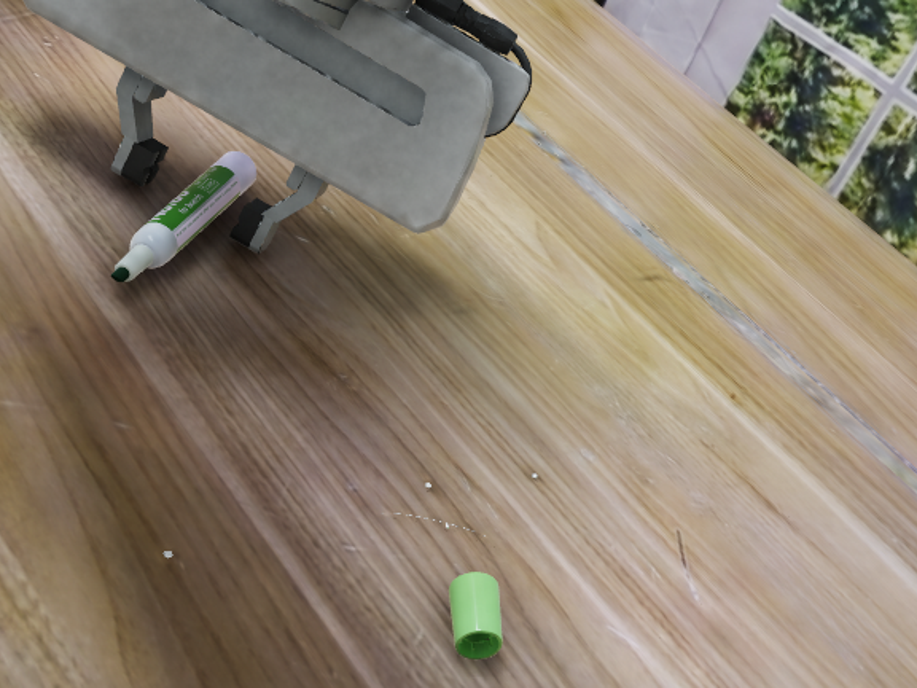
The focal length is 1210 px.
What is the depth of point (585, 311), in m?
0.624
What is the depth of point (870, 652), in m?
0.505
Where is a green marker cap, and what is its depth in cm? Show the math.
Pixel: (478, 599)
Endpoints: (472, 572), (478, 659)
Size in pixels = sqrt((478 - 472)**2 + (659 - 572)**2) = 87 px
True size ~ 2.9 cm
Distance = focal length * true size / size in pixels = 1210 * 2.9 / 87 = 40.3 cm
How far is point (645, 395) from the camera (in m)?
0.585
